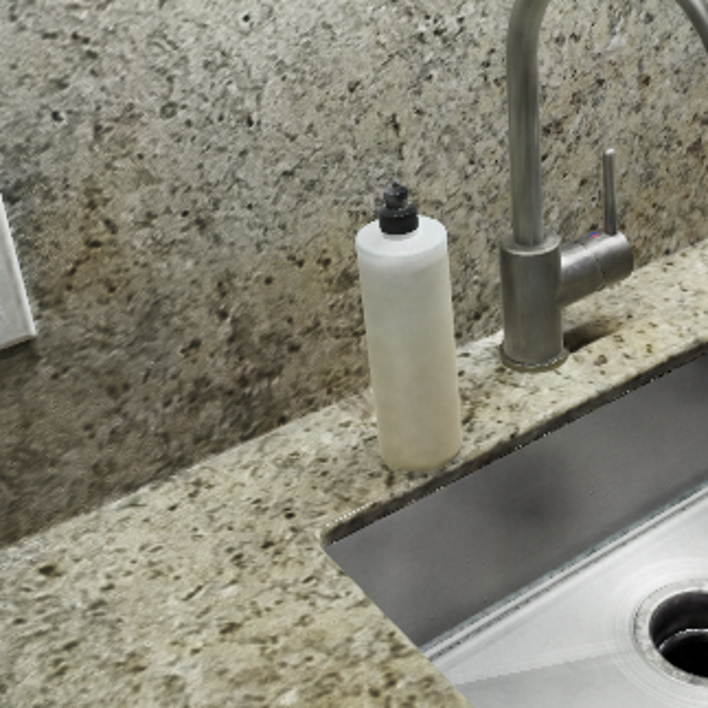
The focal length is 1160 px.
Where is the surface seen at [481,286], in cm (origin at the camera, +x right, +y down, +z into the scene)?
(10.6, -5.8, 95.4)

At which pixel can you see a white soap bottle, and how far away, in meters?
[404,312], 0.766 meters

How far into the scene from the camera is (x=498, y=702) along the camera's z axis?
33.80 inches

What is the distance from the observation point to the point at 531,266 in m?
0.880

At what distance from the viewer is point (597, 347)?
0.950 metres

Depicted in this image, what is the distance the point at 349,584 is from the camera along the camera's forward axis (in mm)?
748

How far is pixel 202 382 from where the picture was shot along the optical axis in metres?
0.844

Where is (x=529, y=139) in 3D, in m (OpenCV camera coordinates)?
(0.130, -0.159, 0.837)

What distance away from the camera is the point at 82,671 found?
71.2cm

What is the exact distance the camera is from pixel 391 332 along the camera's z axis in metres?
0.777

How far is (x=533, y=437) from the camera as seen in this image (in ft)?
2.872
